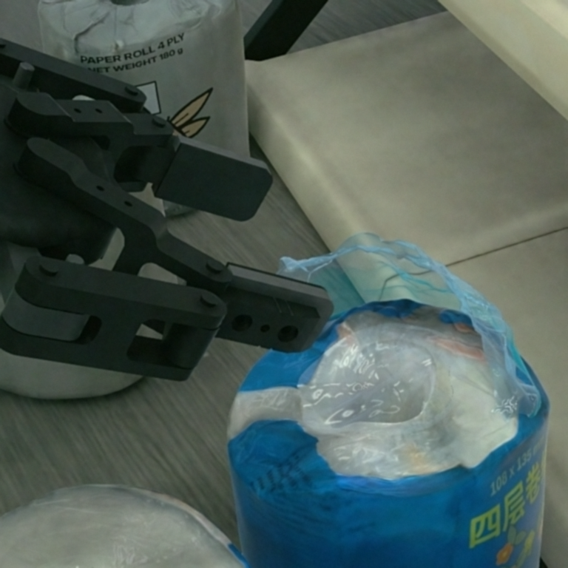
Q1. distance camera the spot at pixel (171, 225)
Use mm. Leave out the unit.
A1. 730

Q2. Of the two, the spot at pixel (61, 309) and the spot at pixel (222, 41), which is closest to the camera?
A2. spot at pixel (61, 309)

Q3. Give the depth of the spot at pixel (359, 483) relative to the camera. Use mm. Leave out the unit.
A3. 401

